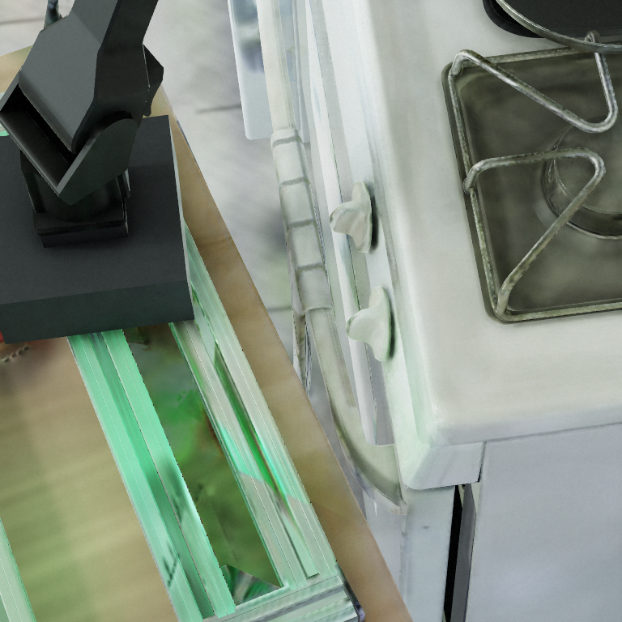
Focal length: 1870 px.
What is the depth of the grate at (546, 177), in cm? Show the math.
Actual size ≈ 10.2 cm
Edges: (463, 188), (604, 171)
Size in pixels = √((604 − 463)² + (188 − 171)²) = 142 px
Distance = focal length × actual size / size in pixels = 1870 × 10.2 / 142 = 134.3 cm
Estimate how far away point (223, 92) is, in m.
2.469
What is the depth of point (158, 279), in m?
1.320
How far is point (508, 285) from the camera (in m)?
1.267
